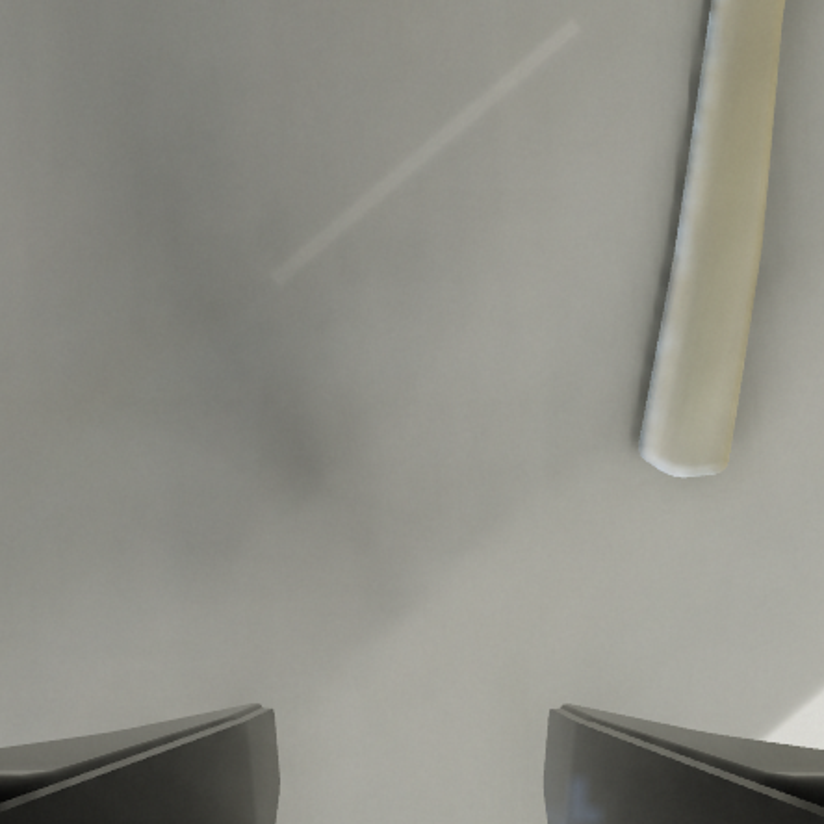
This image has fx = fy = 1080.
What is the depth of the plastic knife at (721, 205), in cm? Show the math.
Real span ≈ 1.1 cm
Edges: (683, 199), (764, 212)
Span in the image = √((764 − 683)² + (212 − 199)²) = 82 px
Distance from the camera = focal length × real span / span in the image = 1080 × 1.1 / 82 = 14.5 cm
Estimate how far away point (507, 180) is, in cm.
14.2
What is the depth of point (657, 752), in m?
0.066
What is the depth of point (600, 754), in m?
0.082
